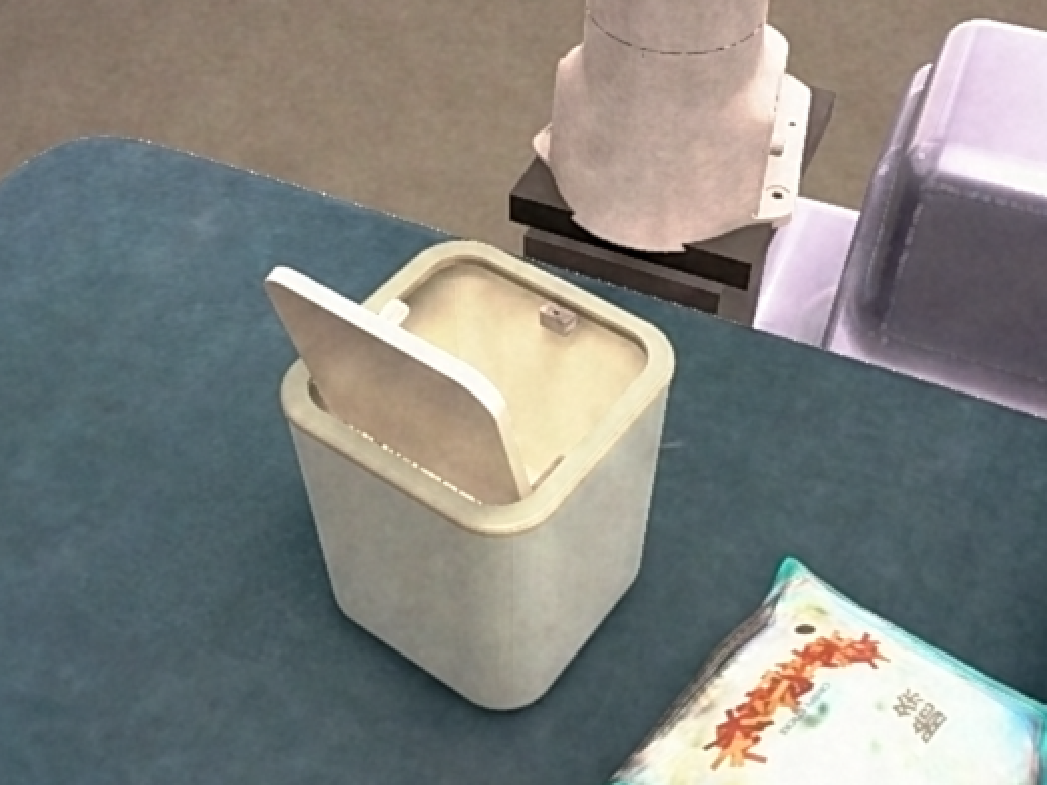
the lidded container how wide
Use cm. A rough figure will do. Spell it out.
sixteen centimetres
